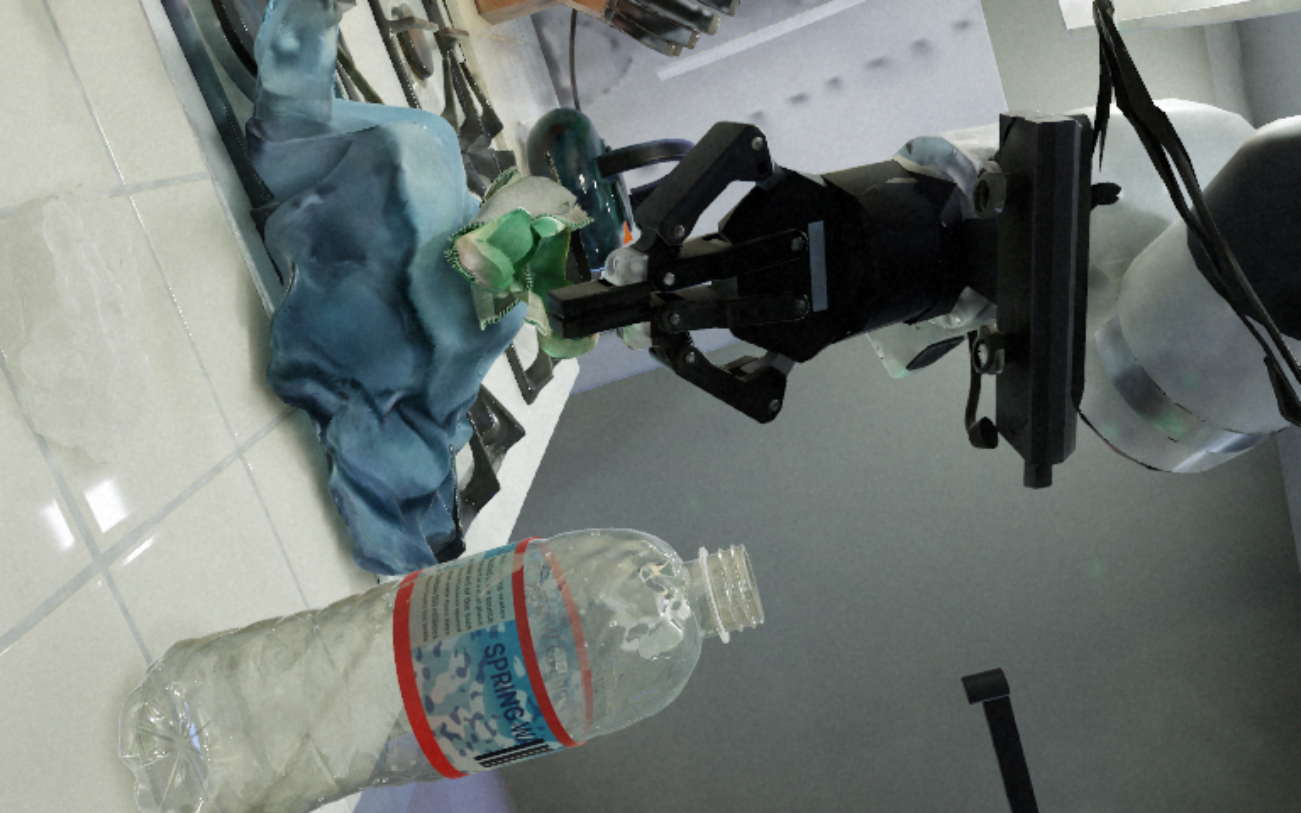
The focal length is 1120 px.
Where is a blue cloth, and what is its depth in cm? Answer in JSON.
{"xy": [349, 356], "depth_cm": 52.2}
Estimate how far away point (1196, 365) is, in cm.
45.2
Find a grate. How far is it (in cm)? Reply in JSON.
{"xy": [487, 127], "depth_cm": 117.3}
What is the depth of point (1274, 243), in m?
0.40
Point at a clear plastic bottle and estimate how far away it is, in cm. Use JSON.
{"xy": [534, 646], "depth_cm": 31.1}
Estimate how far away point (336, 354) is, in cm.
51.7
